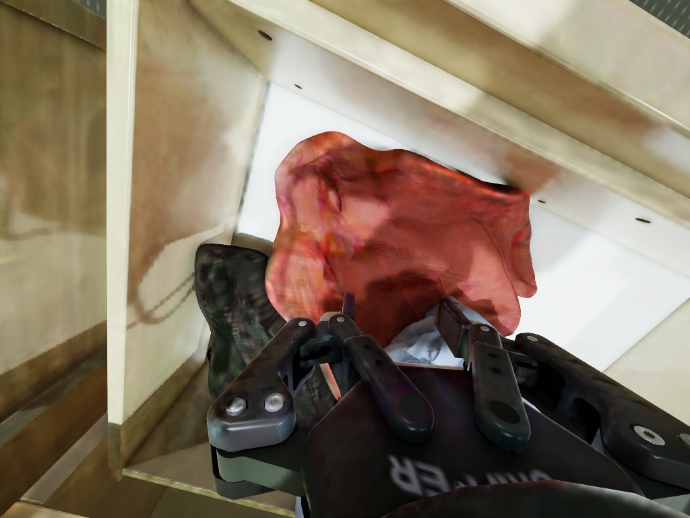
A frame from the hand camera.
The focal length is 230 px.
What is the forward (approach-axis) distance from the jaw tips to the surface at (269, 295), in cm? Roughly 6.2 cm.
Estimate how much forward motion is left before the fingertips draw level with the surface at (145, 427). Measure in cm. Roughly 3.6 cm.
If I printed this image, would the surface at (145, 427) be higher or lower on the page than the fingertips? Lower.
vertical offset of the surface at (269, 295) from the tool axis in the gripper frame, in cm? Down: 2.2 cm.
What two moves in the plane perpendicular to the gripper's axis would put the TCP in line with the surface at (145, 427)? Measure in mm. Left: 261 mm; down: 174 mm.
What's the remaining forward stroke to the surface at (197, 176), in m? Roughly 0.031 m.
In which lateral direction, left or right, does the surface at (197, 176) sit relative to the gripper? Left.
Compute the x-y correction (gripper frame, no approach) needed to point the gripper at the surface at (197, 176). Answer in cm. Left: 15.1 cm; up: 9.1 cm.
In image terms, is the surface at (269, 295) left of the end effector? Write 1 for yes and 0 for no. 1
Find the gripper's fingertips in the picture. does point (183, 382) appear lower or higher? Lower.
